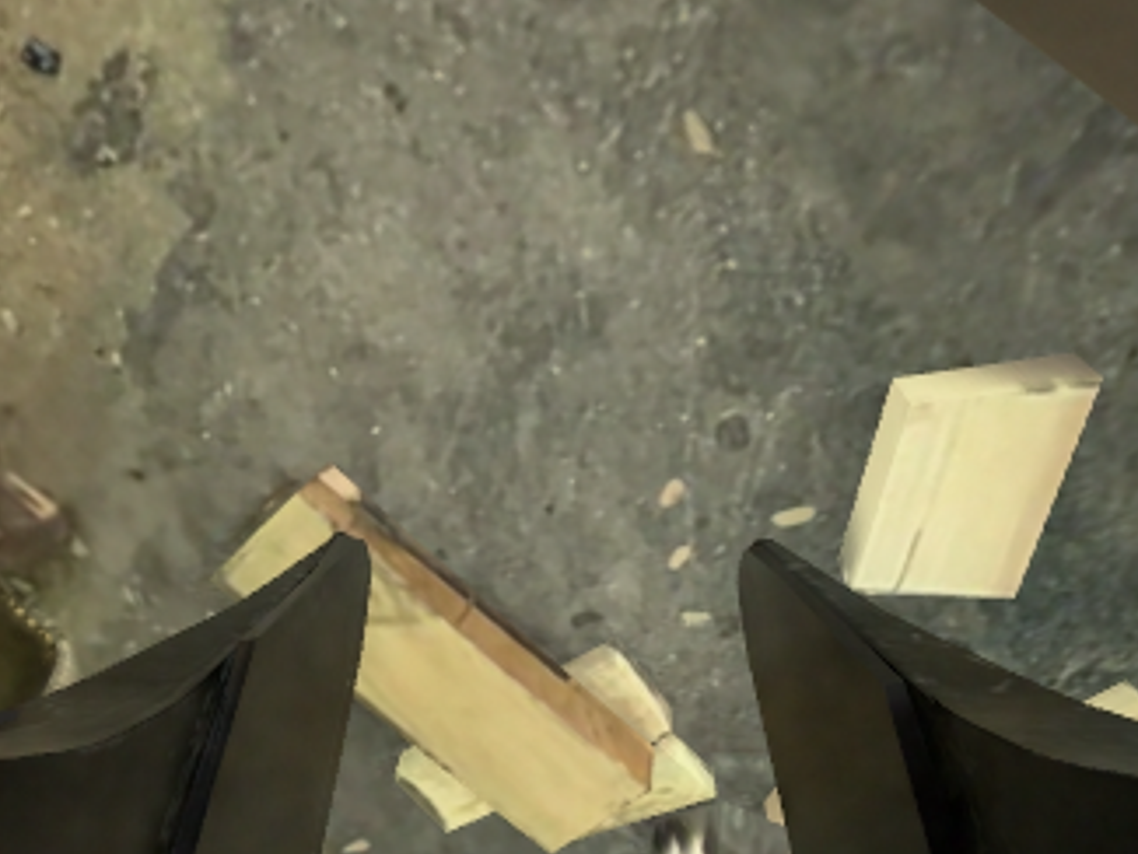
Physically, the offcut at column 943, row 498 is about 5.2 centimetres in length.
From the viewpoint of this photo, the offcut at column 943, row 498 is 17.1 centimetres away.
